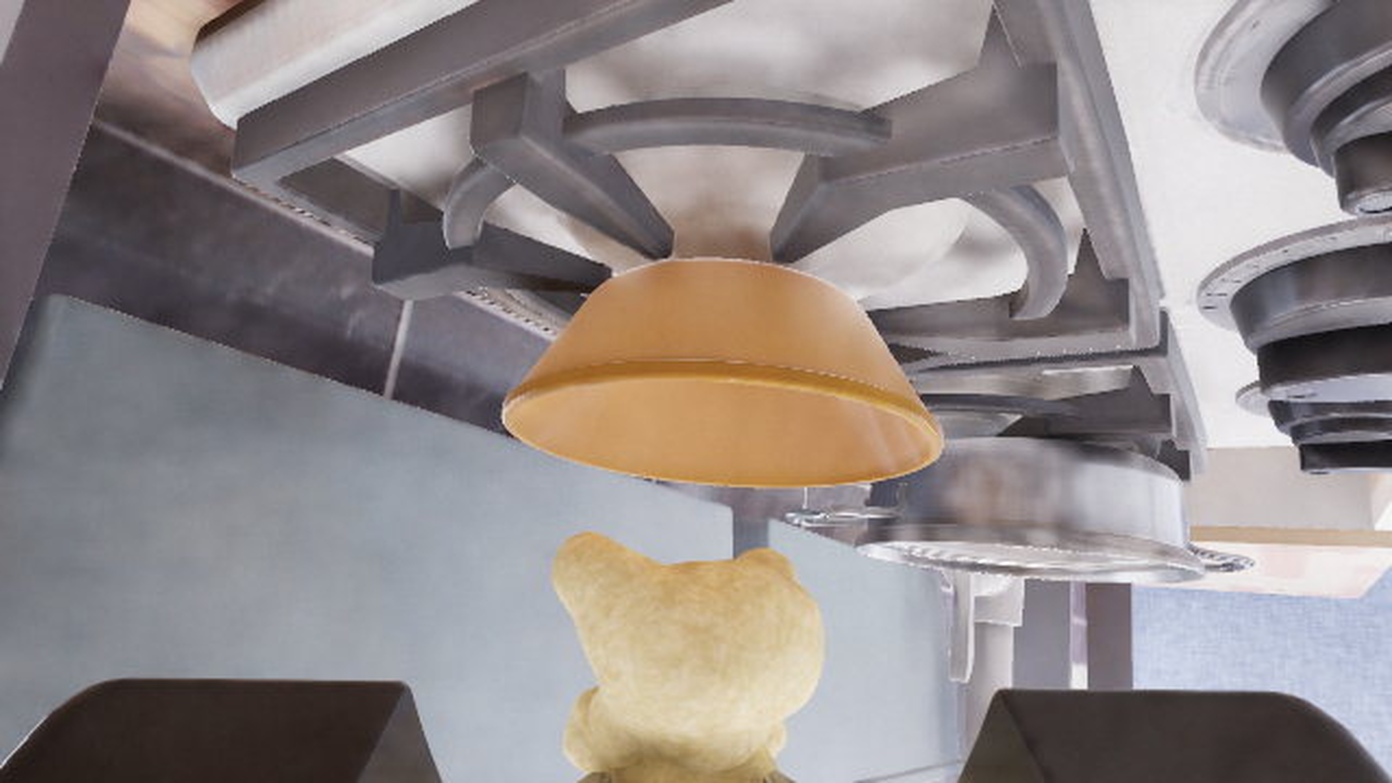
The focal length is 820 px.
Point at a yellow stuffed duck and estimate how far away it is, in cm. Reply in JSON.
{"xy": [647, 623], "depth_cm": 12.8}
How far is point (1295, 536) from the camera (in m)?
0.550
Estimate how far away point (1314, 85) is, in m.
0.096
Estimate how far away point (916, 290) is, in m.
0.189
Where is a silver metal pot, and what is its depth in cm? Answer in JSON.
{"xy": [964, 505], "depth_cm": 21.7}
